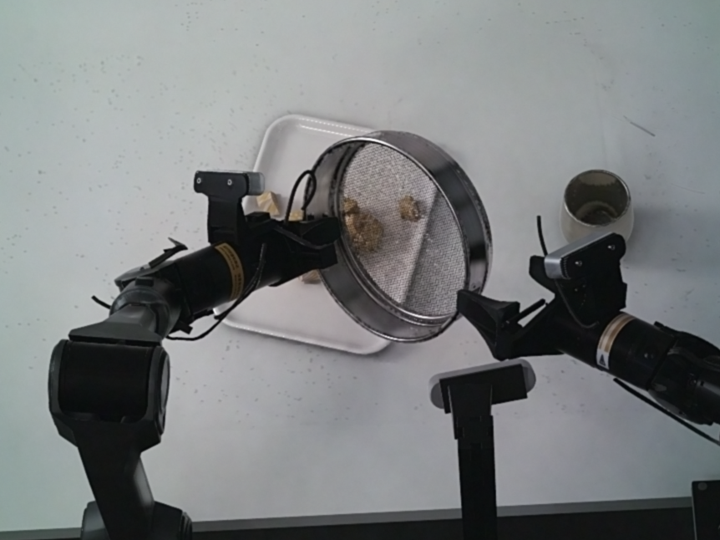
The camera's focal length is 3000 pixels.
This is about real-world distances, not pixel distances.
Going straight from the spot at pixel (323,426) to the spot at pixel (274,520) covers 0.1 m.
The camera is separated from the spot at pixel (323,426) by 3.0 m.
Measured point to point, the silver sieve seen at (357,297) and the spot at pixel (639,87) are 0.4 m apart.
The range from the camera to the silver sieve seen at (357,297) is 2.9 m.
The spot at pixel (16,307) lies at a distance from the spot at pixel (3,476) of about 0.2 m.
